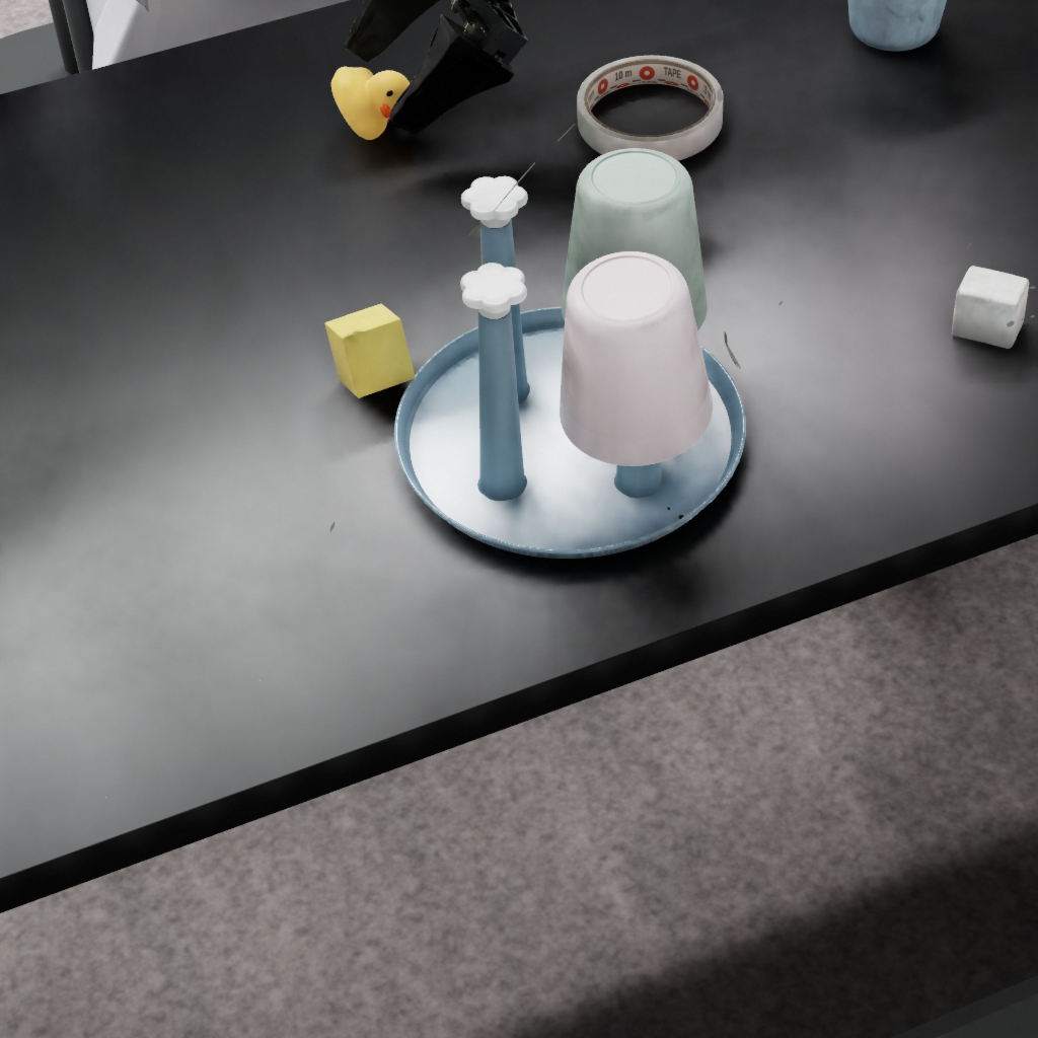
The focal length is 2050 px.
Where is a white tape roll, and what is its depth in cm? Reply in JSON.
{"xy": [664, 71], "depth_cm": 127.9}
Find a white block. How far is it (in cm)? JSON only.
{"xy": [983, 308], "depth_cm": 109.4}
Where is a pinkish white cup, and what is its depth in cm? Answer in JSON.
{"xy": [650, 376], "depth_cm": 94.7}
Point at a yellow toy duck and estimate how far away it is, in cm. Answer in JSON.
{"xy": [357, 101], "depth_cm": 123.1}
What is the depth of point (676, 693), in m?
1.772
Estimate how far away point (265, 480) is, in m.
1.066
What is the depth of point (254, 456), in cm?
107.8
